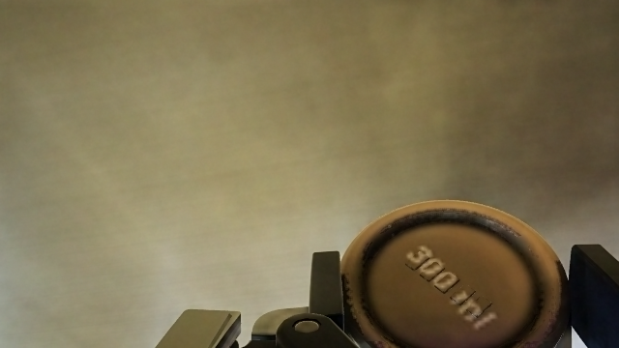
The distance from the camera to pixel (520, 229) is 6 inches.
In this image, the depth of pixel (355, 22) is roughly 6 inches.
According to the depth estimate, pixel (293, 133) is 7 inches from the camera.
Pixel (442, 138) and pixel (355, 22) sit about 2 inches from each other.
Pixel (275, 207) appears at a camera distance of 8 inches.
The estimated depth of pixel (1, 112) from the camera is 7 inches.
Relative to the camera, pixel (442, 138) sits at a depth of 7 inches.
